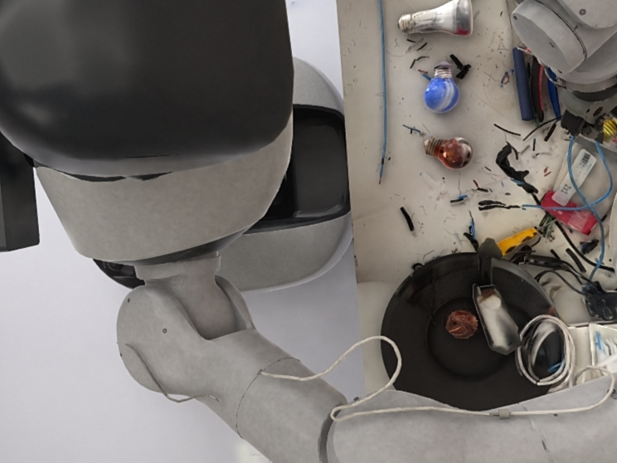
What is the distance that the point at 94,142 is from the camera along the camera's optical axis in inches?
15.31

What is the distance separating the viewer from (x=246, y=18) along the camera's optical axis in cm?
41.5

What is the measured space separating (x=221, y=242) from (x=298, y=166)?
106.2cm

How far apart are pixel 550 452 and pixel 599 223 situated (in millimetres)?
466

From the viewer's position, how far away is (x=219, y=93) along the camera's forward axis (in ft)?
1.326

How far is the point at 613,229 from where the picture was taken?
922 millimetres

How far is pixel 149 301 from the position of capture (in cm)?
71.1

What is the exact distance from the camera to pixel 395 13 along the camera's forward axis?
1.004 metres

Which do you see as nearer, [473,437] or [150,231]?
[473,437]

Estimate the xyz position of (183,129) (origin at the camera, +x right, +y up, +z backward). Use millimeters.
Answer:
(-74, 61, -403)

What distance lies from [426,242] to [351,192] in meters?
0.131

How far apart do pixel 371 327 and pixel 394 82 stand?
360 millimetres

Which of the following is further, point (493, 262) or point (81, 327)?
point (81, 327)

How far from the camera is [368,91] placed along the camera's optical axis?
1013mm

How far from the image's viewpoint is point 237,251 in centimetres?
166.5

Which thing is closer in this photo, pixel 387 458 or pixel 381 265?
pixel 387 458

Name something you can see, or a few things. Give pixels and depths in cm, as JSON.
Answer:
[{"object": "blue light bulb", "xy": [440, 91], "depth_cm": 95.5}, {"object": "amber light bulb", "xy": [461, 157], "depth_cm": 95.3}, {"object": "reflector light bulb", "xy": [443, 17], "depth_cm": 95.5}]

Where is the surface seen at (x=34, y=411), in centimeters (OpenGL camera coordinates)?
(-87.9, -57.6, -216.6)
